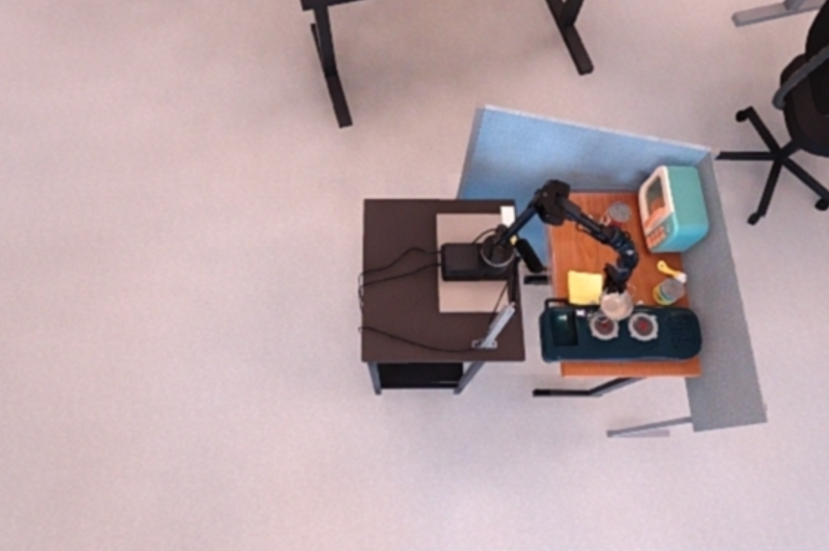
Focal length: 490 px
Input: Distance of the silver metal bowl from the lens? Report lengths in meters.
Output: About 1.4 metres
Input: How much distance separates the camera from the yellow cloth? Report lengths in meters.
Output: About 1.5 metres
